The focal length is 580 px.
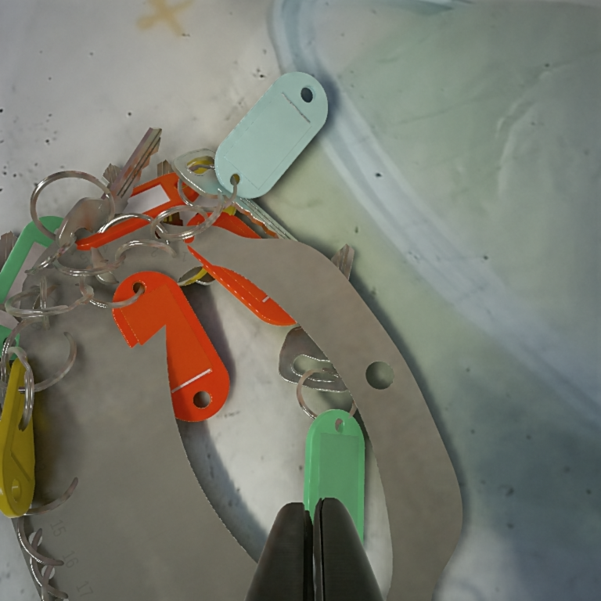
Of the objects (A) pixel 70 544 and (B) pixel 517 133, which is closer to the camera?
(A) pixel 70 544

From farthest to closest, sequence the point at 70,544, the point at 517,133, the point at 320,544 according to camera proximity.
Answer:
the point at 517,133
the point at 70,544
the point at 320,544

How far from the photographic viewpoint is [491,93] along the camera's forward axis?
0.698ft

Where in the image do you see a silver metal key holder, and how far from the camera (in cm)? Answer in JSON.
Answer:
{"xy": [101, 471], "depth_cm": 16.7}

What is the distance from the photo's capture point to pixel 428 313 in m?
0.190

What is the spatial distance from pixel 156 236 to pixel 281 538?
0.409 ft

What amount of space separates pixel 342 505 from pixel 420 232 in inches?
4.86

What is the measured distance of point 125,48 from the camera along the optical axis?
224mm

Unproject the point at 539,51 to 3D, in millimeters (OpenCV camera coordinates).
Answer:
(89, -93, 217)

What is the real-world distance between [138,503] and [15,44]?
180 mm

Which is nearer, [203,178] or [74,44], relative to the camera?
[203,178]

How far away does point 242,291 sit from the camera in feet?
0.600

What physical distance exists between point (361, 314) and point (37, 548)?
0.114 m

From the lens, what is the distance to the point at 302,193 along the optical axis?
0.669 ft

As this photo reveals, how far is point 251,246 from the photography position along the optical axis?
0.187m

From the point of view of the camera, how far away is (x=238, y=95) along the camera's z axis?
216 mm

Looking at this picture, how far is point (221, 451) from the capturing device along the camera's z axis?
0.180 m

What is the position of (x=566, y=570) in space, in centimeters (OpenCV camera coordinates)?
(7.6, 7.7, 16.7)
